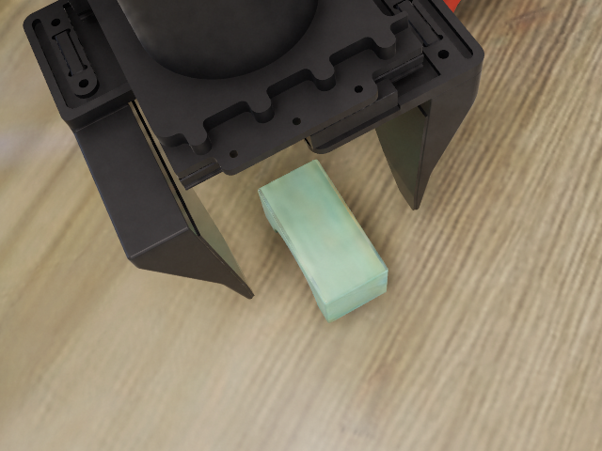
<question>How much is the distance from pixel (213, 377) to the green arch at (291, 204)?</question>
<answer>roughly 8.1cm</answer>
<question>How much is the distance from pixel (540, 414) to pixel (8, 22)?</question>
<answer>roughly 33.8cm</answer>
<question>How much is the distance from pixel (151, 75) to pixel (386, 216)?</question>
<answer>roughly 14.7cm</answer>
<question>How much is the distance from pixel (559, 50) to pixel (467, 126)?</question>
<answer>roughly 6.6cm</answer>
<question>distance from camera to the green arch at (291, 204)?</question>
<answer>Close to 28.5cm.</answer>
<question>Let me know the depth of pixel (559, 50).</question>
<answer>Roughly 33.9cm.</answer>
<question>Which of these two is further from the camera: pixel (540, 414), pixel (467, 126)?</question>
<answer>The more distant is pixel (467, 126).</answer>
